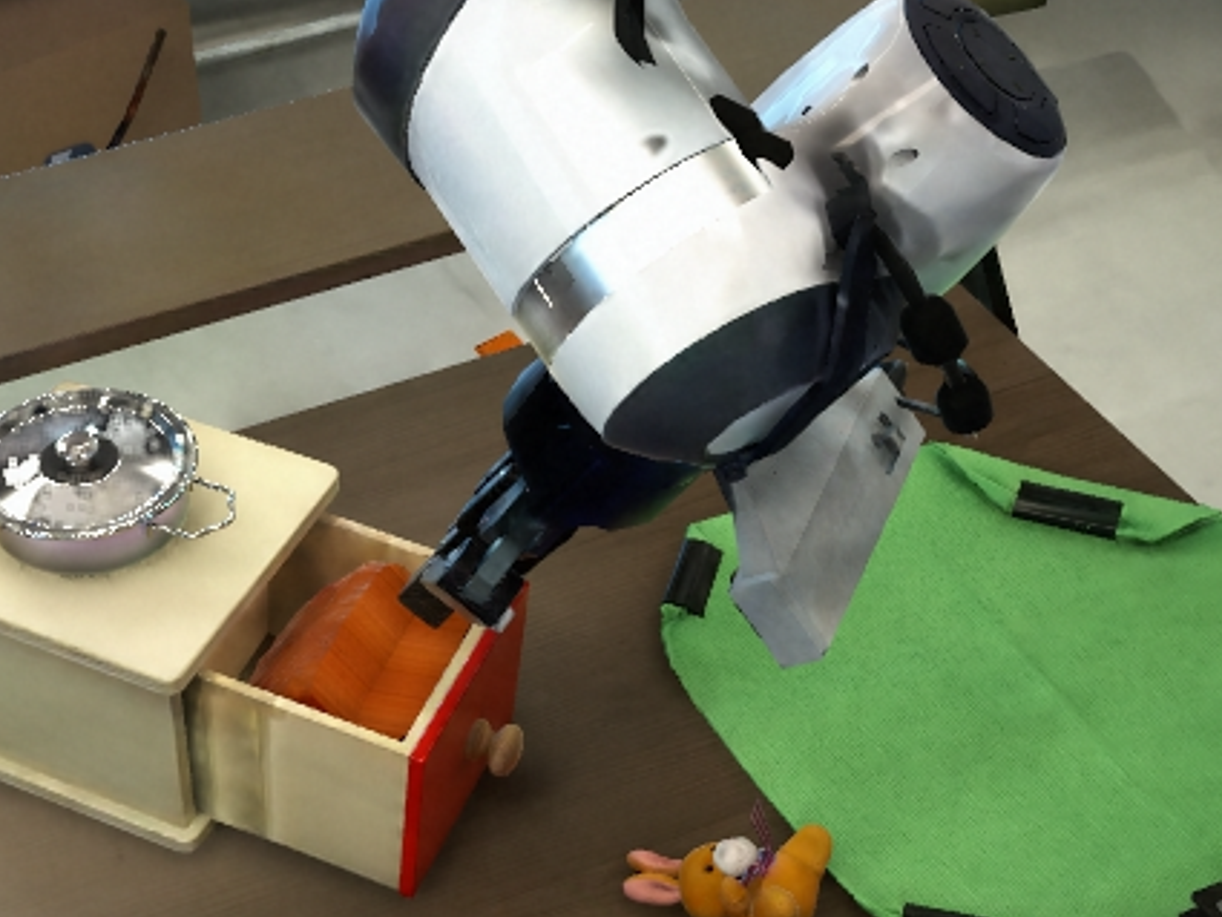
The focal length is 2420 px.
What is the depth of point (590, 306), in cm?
70.5
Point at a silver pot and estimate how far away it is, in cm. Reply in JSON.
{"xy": [64, 556], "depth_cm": 101.8}
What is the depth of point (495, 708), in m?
1.06
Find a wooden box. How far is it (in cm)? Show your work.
Location: (176, 659)
Edges: (132, 833), (284, 450)
Span in pixels = sqrt((284 - 132)**2 + (833 - 450)**2) = 412 px
Real span ~ 18.1 cm
Distance = focal length * real span / span in pixels = 2420 * 18.1 / 412 = 106.3 cm
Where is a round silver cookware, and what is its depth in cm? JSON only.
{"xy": [47, 492], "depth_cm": 102.7}
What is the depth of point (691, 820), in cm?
105.2
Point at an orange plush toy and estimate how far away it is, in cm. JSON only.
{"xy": [754, 895], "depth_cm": 98.6}
